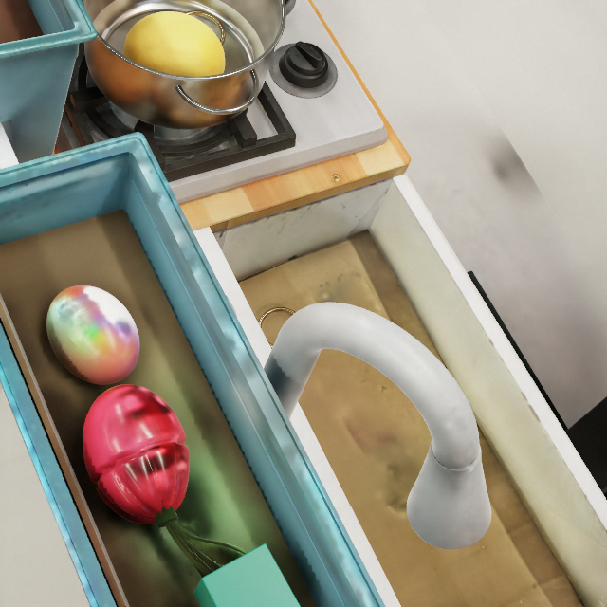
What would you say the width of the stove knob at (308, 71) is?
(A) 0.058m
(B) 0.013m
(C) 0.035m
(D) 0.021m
(C) 0.035m
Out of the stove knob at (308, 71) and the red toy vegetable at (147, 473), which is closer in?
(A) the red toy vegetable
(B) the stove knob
(A) the red toy vegetable
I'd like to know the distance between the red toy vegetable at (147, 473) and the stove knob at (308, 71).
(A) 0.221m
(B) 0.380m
(B) 0.380m
